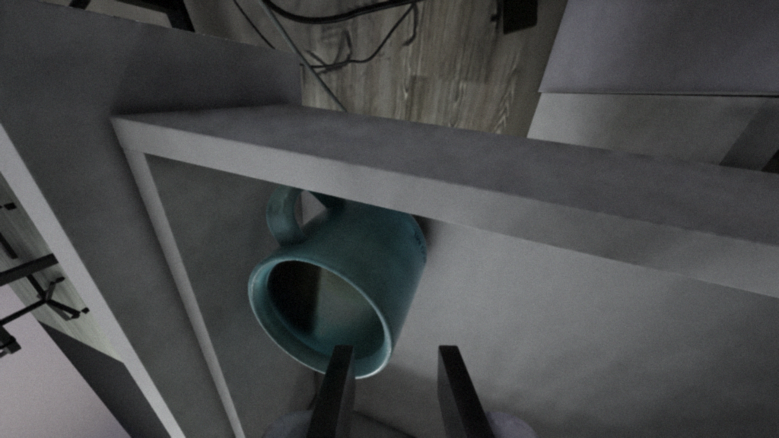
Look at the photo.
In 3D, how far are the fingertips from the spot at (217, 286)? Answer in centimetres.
11.4 centimeters.

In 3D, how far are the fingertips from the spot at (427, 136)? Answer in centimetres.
10.0 centimeters.

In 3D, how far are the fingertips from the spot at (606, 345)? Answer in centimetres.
17.3 centimeters.

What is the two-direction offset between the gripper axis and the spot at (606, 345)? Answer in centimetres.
14.9 centimeters to the right, 4.4 centimeters down.

